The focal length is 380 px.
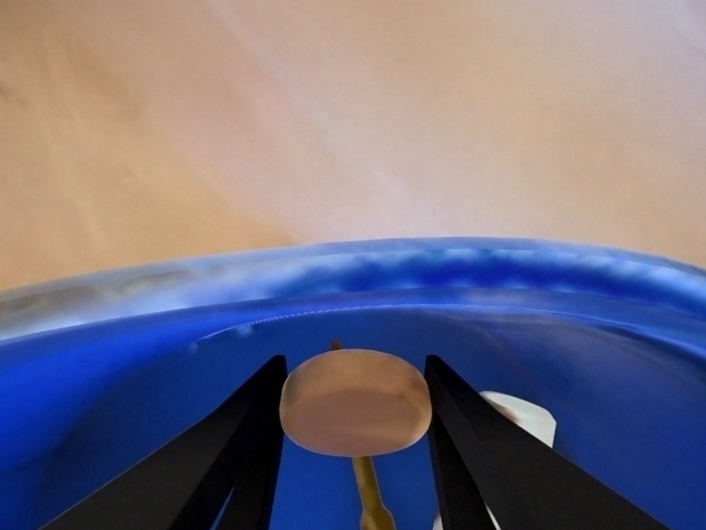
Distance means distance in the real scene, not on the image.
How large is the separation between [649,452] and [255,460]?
9.7cm

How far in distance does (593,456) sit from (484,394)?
38mm

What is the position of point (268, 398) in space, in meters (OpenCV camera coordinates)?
(-0.019, 0.031, 0.087)

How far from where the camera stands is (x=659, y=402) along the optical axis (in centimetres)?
7.8

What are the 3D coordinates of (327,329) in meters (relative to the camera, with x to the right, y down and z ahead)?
(-0.010, 0.025, 0.145)

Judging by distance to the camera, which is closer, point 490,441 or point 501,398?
point 490,441

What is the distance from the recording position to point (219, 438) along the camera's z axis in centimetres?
6.5

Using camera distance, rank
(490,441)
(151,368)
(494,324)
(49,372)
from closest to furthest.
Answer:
(490,441) < (49,372) < (494,324) < (151,368)

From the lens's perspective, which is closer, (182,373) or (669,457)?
(669,457)

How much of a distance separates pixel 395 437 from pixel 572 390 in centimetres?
5.5

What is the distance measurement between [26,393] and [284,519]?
9.8cm

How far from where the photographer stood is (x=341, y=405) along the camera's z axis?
0.092 m

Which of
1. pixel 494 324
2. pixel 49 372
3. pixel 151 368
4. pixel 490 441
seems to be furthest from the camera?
pixel 151 368

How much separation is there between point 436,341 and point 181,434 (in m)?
0.100

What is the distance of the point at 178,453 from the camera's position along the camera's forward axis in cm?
6.0

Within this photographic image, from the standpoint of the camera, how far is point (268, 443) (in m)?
0.094

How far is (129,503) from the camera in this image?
0.163 feet

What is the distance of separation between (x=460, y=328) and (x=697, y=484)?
0.239 feet

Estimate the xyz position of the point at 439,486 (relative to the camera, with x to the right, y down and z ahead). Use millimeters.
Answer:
(21, 54, 92)

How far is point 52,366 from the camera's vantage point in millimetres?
81

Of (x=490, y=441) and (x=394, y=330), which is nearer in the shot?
(x=490, y=441)

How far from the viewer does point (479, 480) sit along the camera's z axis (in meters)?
0.065

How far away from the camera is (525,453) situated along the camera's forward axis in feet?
0.196
